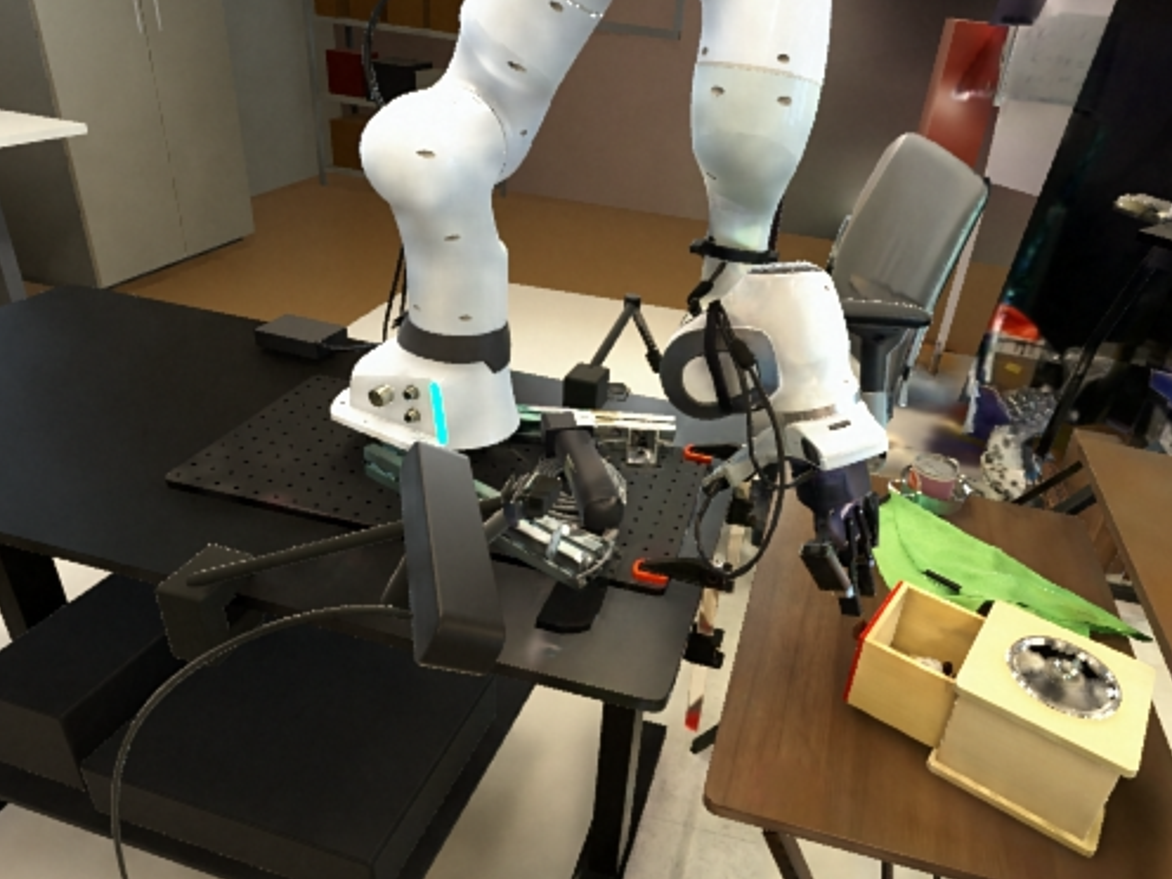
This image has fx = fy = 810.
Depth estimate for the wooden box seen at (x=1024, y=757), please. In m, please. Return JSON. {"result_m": 0.707}
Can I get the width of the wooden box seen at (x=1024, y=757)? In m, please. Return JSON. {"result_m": 0.181}
